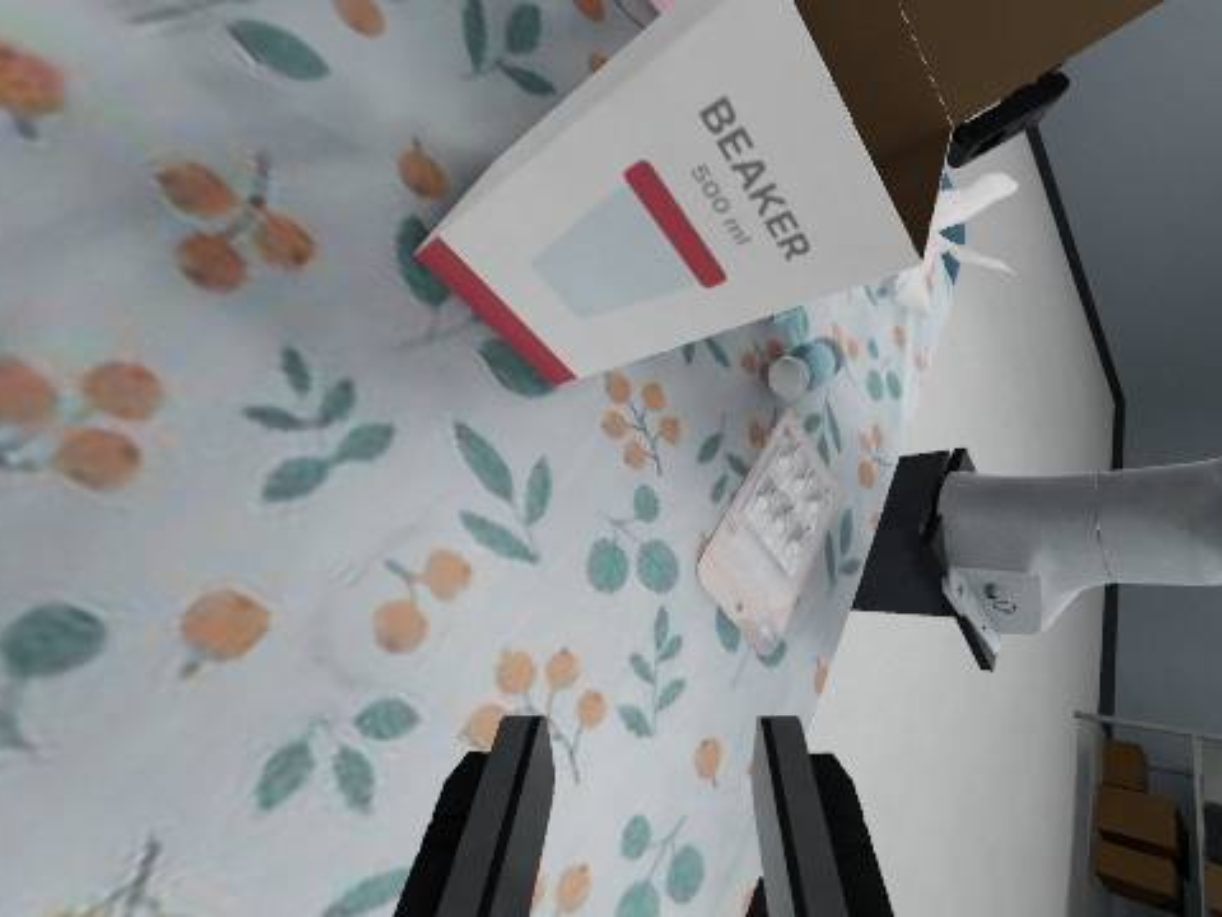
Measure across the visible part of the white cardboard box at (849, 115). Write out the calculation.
Actual span ≈ 28.6 cm
Edges: (420, 259), (1124, 24)
Span in the image = √((1124 - 420)² + (259 - 24)²) = 742 px
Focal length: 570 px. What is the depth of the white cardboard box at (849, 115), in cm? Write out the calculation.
Distance from the camera = focal length × actual span / span in the image = 570 × 28.6 / 742 = 22.0 cm
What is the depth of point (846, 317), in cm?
55.7
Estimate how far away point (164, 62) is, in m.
0.217
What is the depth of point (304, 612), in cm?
22.5
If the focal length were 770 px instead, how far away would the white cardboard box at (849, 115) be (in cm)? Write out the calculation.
Distance from the camera = focal length × actual span / span in the image = 770 × 28.6 / 742 = 29.7 cm
